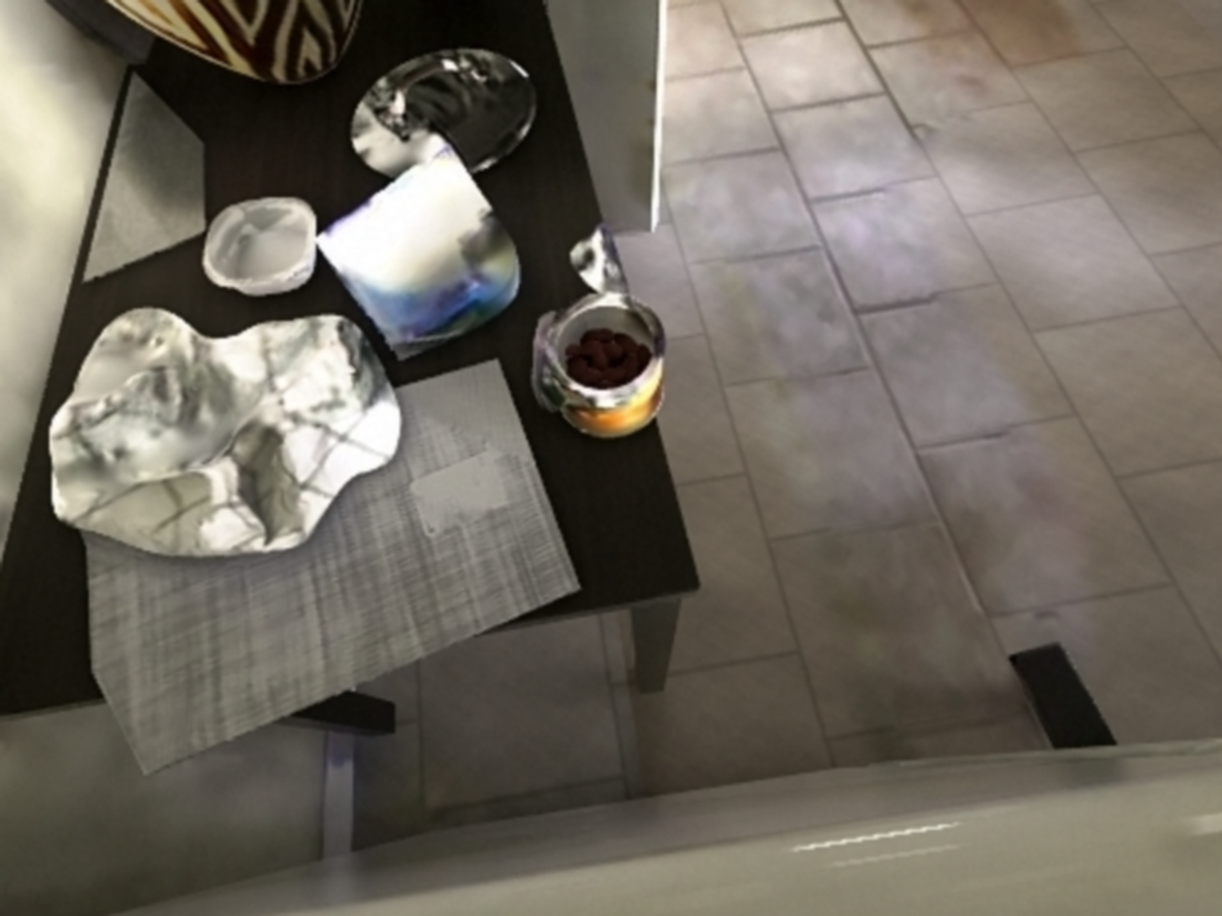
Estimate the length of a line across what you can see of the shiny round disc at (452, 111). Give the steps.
Real span ≈ 18.0 cm
Edges: (355, 115), (535, 109)
Apparent span = √((535 − 355)² + (115 − 109)²) = 180 px
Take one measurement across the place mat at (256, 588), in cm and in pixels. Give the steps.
Real span ≈ 31.5 cm
Edges: (91, 660), (535, 468)
Apparent span = √((535 − 91)² + (660 − 468)²) = 484 px
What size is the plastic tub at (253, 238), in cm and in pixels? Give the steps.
Real span ≈ 9.6 cm
Edges: (205, 246), (315, 246)
Apparent span = 315 − 205 = 110 px
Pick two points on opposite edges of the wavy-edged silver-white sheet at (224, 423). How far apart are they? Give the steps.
Real span ≈ 16.7 cm
Edges: (219, 557), (228, 338)
Apparent span = √((228 − 219)² + (557 − 338)²) = 219 px
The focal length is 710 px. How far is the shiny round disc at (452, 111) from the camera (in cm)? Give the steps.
Depth = focal length × real span ÷ apparent span = 710 × 18.0 ÷ 180 = 71.0 cm
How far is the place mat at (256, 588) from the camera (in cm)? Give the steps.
Depth = focal length × real span ÷ apparent span = 710 × 31.5 ÷ 484 = 46.2 cm
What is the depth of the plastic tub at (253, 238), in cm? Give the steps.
Depth = focal length × real span ÷ apparent span = 710 × 9.6 ÷ 110 = 62.0 cm
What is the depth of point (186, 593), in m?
0.481
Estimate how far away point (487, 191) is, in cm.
65.6
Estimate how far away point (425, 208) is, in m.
0.599
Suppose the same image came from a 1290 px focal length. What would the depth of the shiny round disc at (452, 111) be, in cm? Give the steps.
Depth = focal length × real span ÷ apparent span = 1290 × 18.0 ÷ 180 = 129.0 cm
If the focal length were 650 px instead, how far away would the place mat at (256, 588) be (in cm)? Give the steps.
Depth = focal length × real span ÷ apparent span = 650 × 31.5 ÷ 484 = 42.3 cm
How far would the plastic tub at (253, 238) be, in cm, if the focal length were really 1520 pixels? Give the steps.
Depth = focal length × real span ÷ apparent span = 1520 × 9.6 ÷ 110 = 132.7 cm
